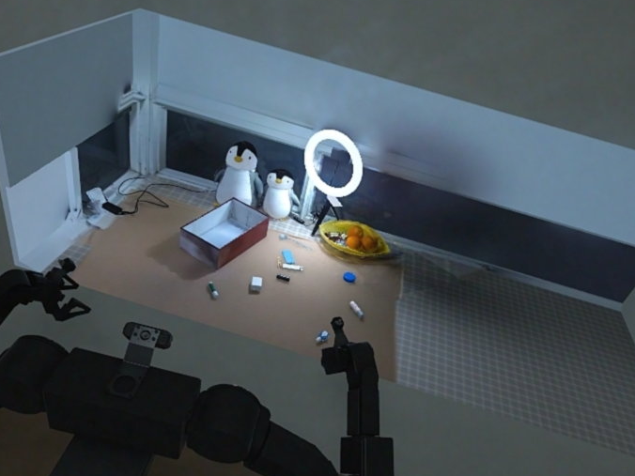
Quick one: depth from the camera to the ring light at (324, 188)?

about 6.7 ft

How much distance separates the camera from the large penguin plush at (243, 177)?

about 7.0 ft

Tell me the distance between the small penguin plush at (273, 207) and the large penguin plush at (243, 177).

about 0.6 ft

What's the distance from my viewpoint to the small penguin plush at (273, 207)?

about 7.2 ft

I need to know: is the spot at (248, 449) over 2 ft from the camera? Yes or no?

yes

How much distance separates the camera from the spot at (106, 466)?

about 3.1 ft

